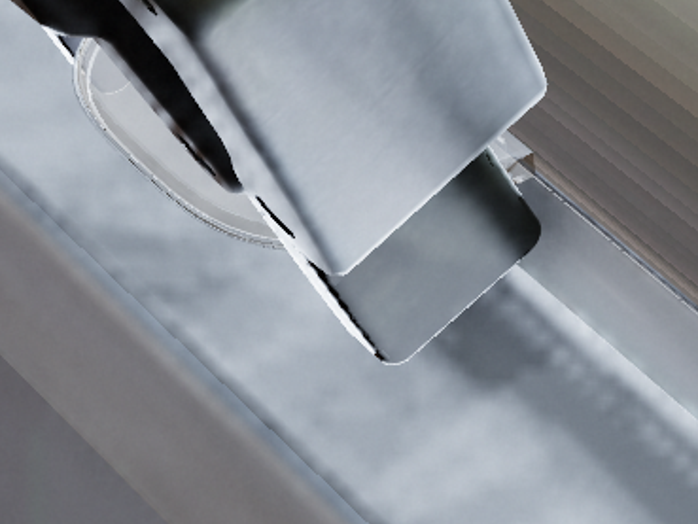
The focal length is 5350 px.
<question>Estimate how far pixel (549, 243) lies from pixel (296, 434) in the physical scene. I need it in cm.</question>
<answer>4.1 cm or so.</answer>
<question>If you measured straight from pixel (390, 263) to pixel (19, 430) with a ruler, what would you get in cm?</question>
<answer>Straight line: 20.5 cm.</answer>
<question>Give the depth of pixel (390, 263) relative to the camera. I need it in cm.</question>
<answer>The camera is 53.3 cm from pixel (390, 263).</answer>
<question>Which one is closer to the lens, pixel (19, 430) or pixel (296, 434), in this image?</question>
<answer>Pretty sure it's pixel (296, 434).</answer>
<question>depth of pixel (549, 243)
I need it in cm.</question>
<answer>Close to 54.7 cm.</answer>
<question>Compute the depth of pixel (451, 460) in camera coordinates. I need it in cm.</question>
<answer>The camera is 56.6 cm from pixel (451, 460).</answer>
<question>I want to know how far pixel (587, 288) is from the camera. I need it in cm.</question>
<answer>Its depth is about 54.3 cm.</answer>
<question>What's the z-distance of pixel (222, 280) from the camera in cm?</question>
<answer>59.2 cm or so.</answer>
